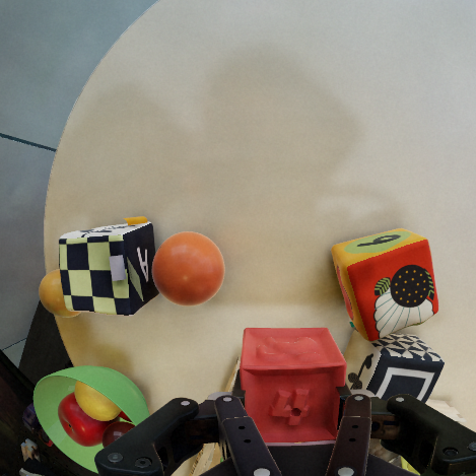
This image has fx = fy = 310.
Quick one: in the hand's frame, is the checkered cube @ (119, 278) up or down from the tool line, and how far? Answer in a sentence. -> Move the gripper 4.9 centimetres up.
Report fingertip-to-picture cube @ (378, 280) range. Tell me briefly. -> 11.5 centimetres from the fingertips.
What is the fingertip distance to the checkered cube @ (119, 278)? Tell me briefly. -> Close to 16.1 centimetres.
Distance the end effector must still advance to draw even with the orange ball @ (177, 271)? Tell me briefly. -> About 7.8 centimetres.
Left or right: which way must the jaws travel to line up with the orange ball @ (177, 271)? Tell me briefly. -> My answer: left.
